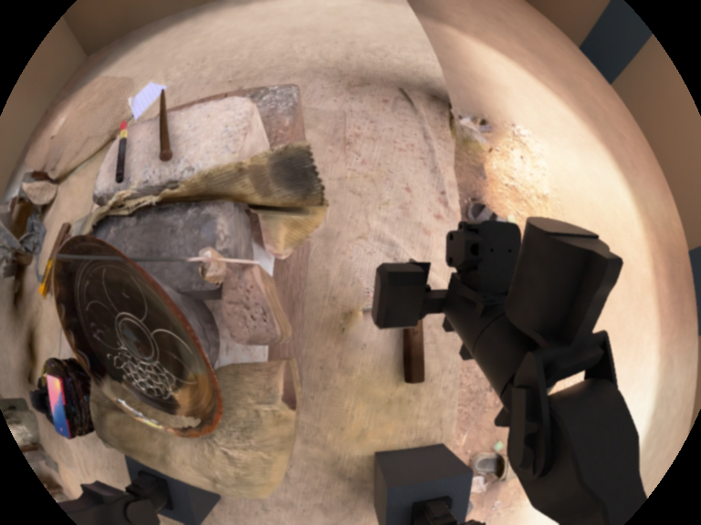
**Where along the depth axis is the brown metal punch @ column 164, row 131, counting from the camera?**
about 0.182 meters

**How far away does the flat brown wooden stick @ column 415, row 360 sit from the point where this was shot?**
about 0.441 meters

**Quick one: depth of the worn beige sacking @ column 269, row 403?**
about 0.194 meters

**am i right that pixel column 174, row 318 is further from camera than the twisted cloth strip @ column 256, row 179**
no

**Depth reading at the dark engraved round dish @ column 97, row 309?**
about 0.158 meters

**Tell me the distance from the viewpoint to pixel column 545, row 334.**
about 0.115 meters

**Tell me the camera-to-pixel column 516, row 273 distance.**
about 0.137 meters

